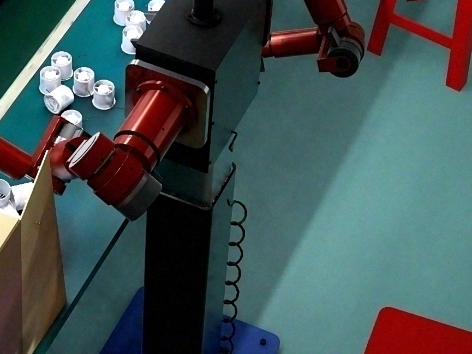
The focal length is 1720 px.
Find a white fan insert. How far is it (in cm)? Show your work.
Position in the image: (106, 99)
Edge pixels: (103, 79), (103, 109)
Size in pixels = 109 − 79 = 30 px
Physical size ≈ 7.3 cm
Depth = focal length × physical size ÷ size in pixels = 1720 × 7.3 ÷ 30 = 418.5 cm
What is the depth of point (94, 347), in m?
4.599
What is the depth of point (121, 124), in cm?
418.3
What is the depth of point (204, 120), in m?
3.574
